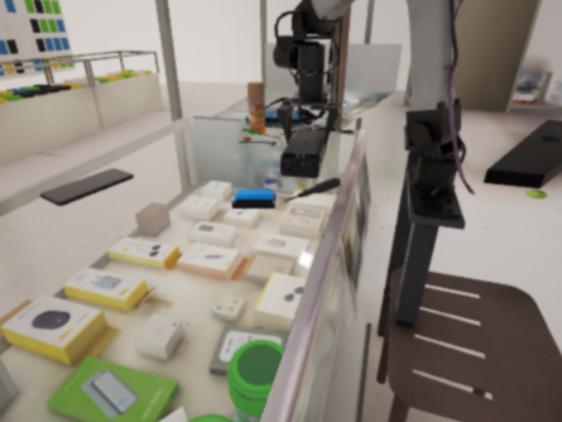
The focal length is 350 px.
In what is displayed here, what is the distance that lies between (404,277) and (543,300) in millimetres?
1156

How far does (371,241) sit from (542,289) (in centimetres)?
74.2

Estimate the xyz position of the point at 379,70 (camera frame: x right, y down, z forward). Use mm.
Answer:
(542, -776, 1885)

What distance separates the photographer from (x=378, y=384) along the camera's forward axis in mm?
1131

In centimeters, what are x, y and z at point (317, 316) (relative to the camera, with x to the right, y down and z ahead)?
(4.1, 11.7, 39.2)

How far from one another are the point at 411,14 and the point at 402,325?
0.609 metres

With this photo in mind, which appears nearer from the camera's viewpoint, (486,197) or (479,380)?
(479,380)

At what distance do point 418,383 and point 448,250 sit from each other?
127.8cm

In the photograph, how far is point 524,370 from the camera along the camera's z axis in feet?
2.232

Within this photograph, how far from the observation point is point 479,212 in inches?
83.76

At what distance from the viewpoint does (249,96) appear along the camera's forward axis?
985mm

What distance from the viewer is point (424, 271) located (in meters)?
0.692

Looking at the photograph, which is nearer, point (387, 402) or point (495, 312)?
point (495, 312)

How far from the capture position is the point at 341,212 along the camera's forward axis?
601 mm

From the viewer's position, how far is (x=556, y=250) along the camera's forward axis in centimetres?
178.2

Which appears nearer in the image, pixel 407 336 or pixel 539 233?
pixel 407 336

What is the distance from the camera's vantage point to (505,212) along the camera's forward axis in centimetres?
212.8

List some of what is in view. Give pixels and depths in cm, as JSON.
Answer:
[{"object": "blue battery pack", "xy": [263, 195], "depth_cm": 61.3}, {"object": "black phone", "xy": [77, 191], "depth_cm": 65.8}, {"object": "black screwdriver", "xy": [327, 186], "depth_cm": 66.5}, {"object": "bottle", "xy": [258, 121], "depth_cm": 101.5}, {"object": "black plastic case", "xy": [306, 139], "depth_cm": 79.9}]
